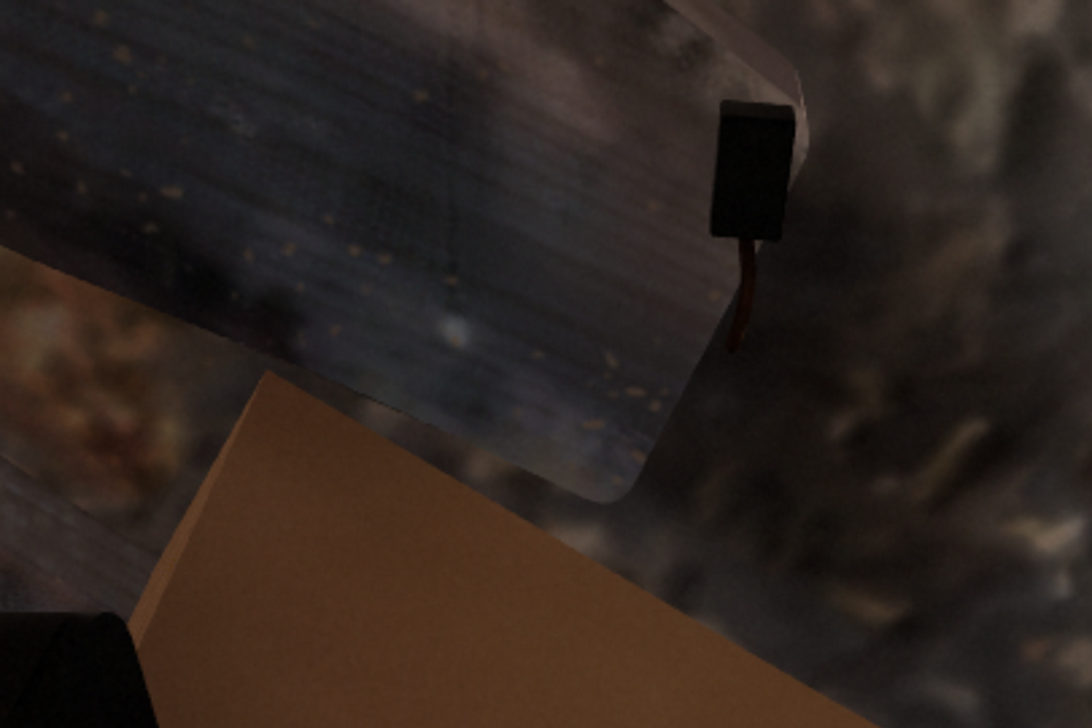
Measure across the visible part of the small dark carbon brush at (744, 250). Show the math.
Physical size: about 2.9 cm
Edges: (734, 353), (759, 102)
Size in the image = sqrt((759 - 734)^2 + (353 - 102)^2) = 252 px
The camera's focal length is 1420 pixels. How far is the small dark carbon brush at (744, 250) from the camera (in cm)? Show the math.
Depth = focal length * physical size / size in the image = 1420 * 2.9 / 252 = 16.3 cm
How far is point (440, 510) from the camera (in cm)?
19.0
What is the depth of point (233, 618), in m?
0.152
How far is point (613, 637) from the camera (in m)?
0.195
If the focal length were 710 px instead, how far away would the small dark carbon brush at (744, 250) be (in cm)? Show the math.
Depth = focal length * physical size / size in the image = 710 * 2.9 / 252 = 8.2 cm
